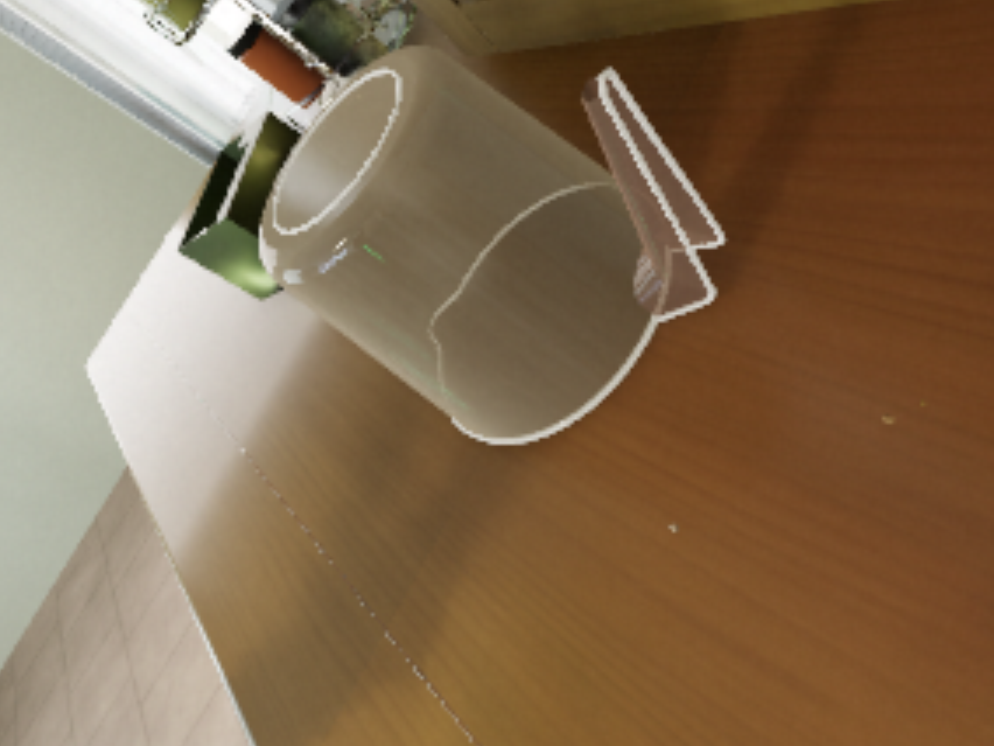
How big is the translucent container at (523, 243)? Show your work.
True size ~ 15.3 cm
Edge pixels: (355, 77), (624, 374)
Size in pixels = sqrt((624 - 355)**2 + (374 - 77)**2) = 401 px
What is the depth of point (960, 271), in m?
0.223
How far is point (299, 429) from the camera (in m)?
0.459
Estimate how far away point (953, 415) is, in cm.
20.6
